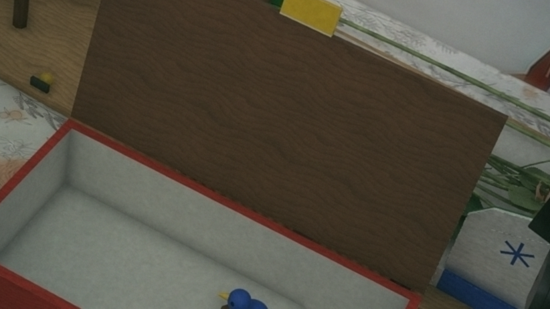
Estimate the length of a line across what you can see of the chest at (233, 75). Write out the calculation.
True size ≈ 32.9 cm
Edge pixels: (99, 7), (470, 195)
Size in pixels = sqrt((470 - 99)^2 + (195 - 7)^2) = 416 px
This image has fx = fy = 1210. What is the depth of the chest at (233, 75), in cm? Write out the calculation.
Distance = focal length * true size / size in pixels = 1210 * 32.9 / 416 = 95.7 cm
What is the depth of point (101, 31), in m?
0.983
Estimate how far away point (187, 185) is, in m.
0.998
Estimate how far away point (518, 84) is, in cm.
131.0
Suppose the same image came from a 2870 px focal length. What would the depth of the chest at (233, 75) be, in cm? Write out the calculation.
Distance = focal length * true size / size in pixels = 2870 * 32.9 / 416 = 227.0 cm
